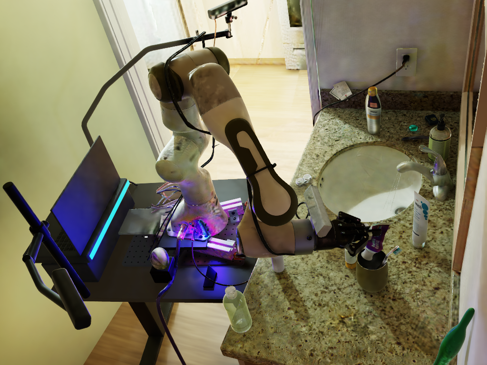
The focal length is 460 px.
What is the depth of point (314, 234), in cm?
110.8
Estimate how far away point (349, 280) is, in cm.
131.9
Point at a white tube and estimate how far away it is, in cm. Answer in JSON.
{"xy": [419, 214], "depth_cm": 128.3}
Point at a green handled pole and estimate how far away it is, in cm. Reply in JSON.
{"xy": [448, 354], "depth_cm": 85.0}
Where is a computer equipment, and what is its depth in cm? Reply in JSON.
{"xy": [70, 225], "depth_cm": 150.9}
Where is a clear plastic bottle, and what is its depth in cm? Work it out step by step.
Pixel: (236, 315)
Edge pixels: (227, 315), (248, 308)
Size in pixels = sqrt((248 - 227)**2 + (315 - 308)**2) = 22 px
Actual size ~ 5.7 cm
Distance from the camera = focal length * actual size / size in pixels = 460 * 5.7 / 22 = 119.2 cm
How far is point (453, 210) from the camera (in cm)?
144.2
